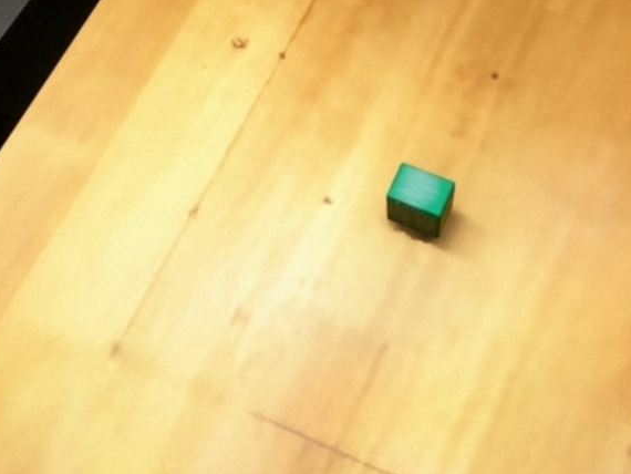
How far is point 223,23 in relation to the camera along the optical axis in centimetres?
65.9

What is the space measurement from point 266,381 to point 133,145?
0.615 ft

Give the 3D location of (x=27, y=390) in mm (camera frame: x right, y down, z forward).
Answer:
(-177, 94, 578)

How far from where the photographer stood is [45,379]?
580 millimetres

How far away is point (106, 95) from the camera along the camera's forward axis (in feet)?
2.12

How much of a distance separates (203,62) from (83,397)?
9.47 inches

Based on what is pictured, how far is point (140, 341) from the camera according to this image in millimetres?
583

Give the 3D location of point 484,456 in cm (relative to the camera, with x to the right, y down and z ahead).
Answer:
(9.8, 12.8, 54.1)

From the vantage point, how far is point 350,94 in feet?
2.07

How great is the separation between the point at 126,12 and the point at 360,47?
17.2 cm

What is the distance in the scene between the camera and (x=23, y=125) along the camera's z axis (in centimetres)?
64.4

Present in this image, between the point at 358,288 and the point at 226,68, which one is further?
the point at 226,68

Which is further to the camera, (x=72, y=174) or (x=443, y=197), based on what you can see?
(x=72, y=174)

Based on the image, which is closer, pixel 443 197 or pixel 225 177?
pixel 443 197

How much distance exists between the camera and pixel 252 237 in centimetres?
60.1

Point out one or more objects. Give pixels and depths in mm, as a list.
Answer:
- green block (431, 202): 557 mm

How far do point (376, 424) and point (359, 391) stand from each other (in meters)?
0.02

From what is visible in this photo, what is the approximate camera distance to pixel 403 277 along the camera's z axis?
583 millimetres
